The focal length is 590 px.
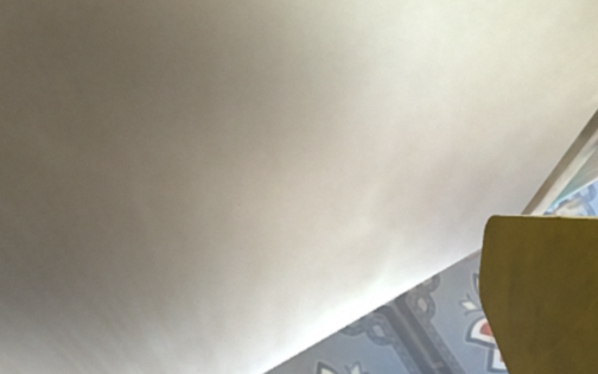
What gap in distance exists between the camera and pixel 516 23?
1.736 feet

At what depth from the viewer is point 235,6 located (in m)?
0.329

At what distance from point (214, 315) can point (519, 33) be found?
45.2 cm

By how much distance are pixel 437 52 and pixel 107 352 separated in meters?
0.452

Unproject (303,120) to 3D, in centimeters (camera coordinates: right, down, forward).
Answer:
(0.2, -5.3, 47.0)

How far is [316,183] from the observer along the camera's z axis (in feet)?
1.890

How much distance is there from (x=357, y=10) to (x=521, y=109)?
1.269 ft

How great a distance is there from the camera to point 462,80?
1.850ft

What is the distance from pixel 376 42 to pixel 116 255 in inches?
10.64

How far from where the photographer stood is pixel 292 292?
2.603 feet

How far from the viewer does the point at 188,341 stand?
0.734m

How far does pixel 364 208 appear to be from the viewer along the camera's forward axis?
2.282 ft

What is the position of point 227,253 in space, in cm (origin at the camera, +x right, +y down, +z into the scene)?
(-7.3, 6.6, 59.7)

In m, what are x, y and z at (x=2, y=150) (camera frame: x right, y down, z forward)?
(-0.166, -0.021, 0.324)

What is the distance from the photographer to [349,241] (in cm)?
75.6

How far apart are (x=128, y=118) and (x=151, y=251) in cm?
18.5

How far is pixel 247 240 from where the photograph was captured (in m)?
0.597

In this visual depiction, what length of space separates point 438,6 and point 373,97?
94 mm
